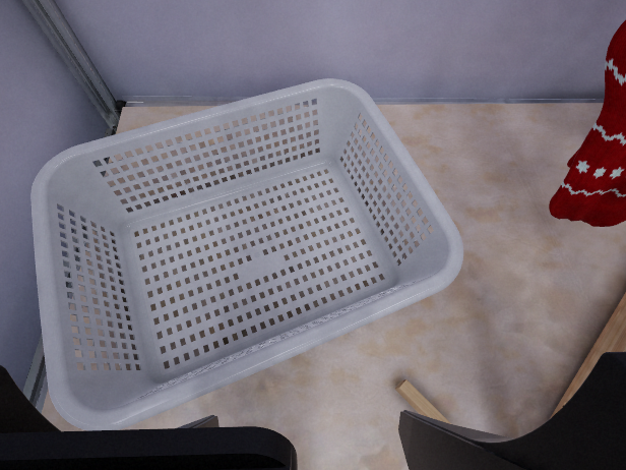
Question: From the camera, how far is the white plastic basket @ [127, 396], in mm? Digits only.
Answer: 299

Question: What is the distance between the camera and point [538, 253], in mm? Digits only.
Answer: 437

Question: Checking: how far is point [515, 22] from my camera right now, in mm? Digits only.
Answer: 452

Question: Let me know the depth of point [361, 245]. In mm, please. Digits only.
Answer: 433

